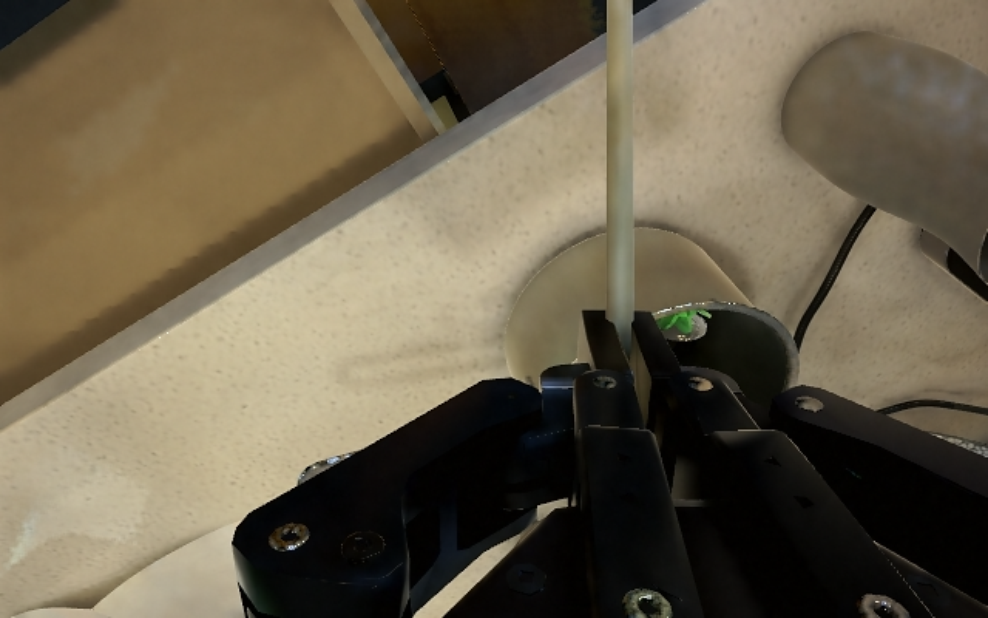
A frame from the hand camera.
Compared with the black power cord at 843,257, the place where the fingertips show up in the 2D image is lower.
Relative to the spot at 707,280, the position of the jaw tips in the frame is lower.
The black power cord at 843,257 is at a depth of 0.462 m.
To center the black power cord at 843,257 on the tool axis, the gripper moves 0.213 m to the right and 0.068 m down.
